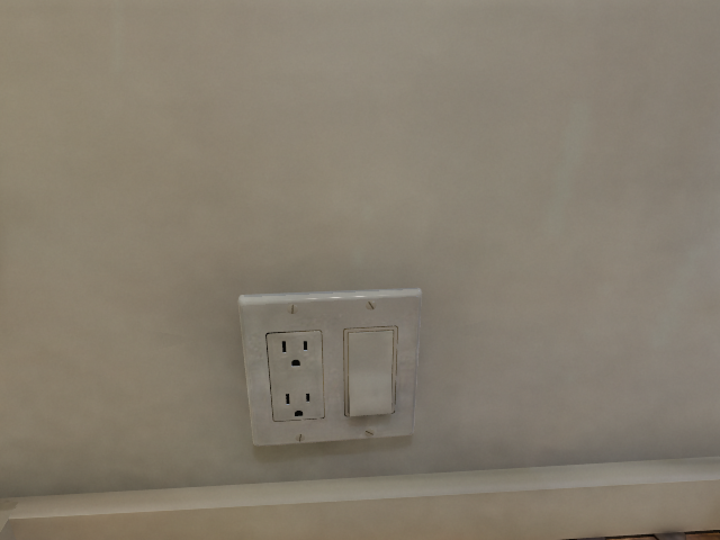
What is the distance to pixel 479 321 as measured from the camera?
0.34 meters

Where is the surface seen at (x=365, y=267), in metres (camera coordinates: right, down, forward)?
(0.003, -0.002, 0.315)

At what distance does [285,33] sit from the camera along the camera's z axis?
25.9 cm

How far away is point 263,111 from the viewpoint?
27.3 cm

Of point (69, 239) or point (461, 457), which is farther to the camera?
point (461, 457)

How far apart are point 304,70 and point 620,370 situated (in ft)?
0.92

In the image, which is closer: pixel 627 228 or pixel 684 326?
pixel 627 228

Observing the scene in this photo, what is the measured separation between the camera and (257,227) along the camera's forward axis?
0.30 meters

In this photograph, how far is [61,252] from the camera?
295 mm

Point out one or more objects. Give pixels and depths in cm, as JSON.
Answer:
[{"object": "white wall plate", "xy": [308, 390], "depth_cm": 33.9}]

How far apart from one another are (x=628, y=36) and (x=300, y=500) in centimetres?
33.9

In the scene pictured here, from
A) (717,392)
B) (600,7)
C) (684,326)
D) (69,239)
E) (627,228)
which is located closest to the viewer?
(600,7)

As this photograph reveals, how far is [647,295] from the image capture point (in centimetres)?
34.1

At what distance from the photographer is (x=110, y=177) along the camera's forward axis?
28.0 centimetres

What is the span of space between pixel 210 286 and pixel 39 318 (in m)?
0.10

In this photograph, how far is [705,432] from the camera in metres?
0.40

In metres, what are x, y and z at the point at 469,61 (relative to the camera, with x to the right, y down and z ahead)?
(0.055, -0.105, 0.272)

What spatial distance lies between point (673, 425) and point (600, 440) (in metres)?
0.05
